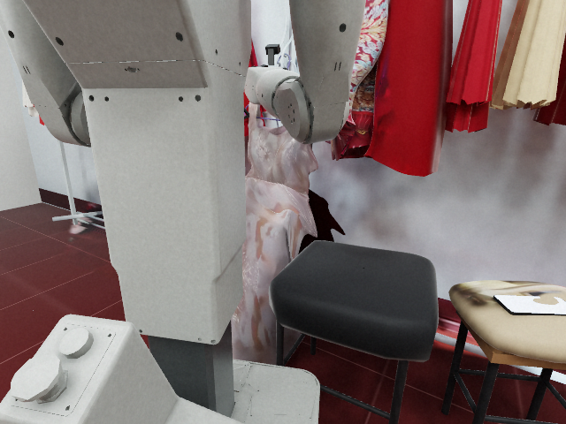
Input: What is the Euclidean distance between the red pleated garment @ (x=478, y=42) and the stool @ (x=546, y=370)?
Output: 89.4 cm.
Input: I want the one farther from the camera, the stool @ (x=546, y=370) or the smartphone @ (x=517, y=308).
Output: The stool.
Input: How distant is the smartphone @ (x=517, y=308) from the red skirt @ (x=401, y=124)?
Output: 52.0 cm.
